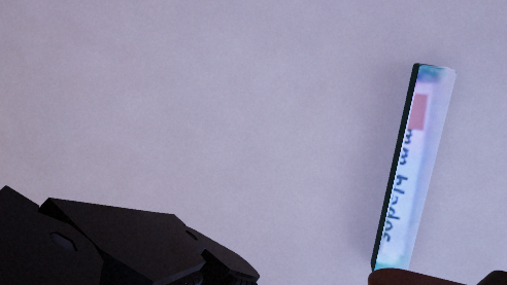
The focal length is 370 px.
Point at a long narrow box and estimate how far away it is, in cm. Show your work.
Position in the image: (431, 110)
Opposite edges: (391, 165), (431, 173)
Size in the image = sqrt((431 - 391)**2 + (173 - 165)**2) = 41 px
Physical size ~ 1.9 cm
Distance from the camera = focal length * physical size / size in the image = 370 * 1.9 / 41 = 17.1 cm
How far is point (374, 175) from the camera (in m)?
0.200
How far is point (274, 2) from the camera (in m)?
0.184
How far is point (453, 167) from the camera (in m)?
0.195
